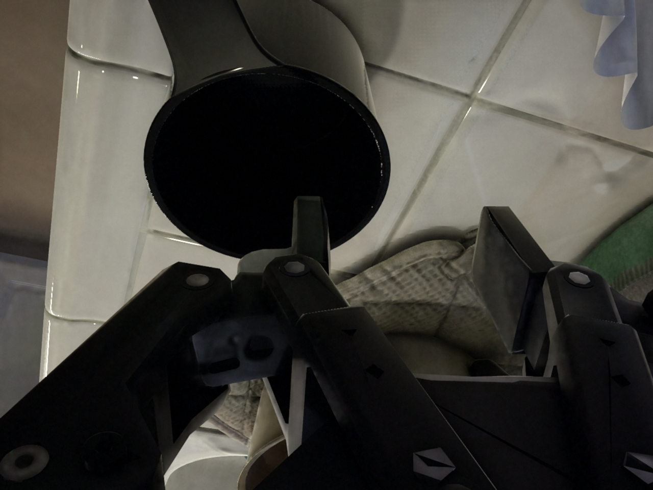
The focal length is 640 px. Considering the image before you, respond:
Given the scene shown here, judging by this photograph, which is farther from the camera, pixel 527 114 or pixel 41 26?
pixel 41 26

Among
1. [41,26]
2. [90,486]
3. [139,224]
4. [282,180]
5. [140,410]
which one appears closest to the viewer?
[90,486]

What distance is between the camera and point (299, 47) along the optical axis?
189mm

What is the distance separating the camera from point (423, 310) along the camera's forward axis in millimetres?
328

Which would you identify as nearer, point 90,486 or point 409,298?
point 90,486

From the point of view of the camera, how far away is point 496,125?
264 millimetres

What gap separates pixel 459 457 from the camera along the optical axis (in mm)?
76

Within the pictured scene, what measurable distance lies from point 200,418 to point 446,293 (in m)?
0.215

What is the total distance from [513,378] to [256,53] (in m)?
0.113

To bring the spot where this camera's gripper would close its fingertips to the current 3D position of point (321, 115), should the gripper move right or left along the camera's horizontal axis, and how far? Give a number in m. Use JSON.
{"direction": "left", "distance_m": 0.021}

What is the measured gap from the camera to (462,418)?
0.301 ft

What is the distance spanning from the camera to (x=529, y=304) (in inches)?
5.44

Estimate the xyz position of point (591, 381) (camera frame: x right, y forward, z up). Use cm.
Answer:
(3.8, 9.1, -1.9)

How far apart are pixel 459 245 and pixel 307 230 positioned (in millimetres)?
169

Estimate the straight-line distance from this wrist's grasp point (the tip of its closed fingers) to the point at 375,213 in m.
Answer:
0.042

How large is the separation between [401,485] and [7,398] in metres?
1.345

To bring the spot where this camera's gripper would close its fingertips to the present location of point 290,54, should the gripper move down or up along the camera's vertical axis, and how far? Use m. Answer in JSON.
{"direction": "up", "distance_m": 0.051}

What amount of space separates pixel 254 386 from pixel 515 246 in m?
0.256

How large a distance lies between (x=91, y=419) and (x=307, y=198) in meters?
0.091

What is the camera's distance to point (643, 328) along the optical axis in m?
0.123

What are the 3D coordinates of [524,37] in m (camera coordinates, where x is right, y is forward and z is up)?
(0.073, 0.237, 0.077)

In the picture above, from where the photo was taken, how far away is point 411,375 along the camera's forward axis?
0.088 meters

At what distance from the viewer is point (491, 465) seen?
0.083 metres

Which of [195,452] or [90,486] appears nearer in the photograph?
[90,486]

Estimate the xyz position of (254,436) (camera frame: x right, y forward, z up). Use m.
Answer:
(-0.038, 0.341, -0.102)

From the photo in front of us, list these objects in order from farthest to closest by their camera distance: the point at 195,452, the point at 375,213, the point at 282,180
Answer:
the point at 195,452 → the point at 282,180 → the point at 375,213

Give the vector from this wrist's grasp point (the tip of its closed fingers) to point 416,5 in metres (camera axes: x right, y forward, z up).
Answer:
(0.013, 0.055, 0.082)
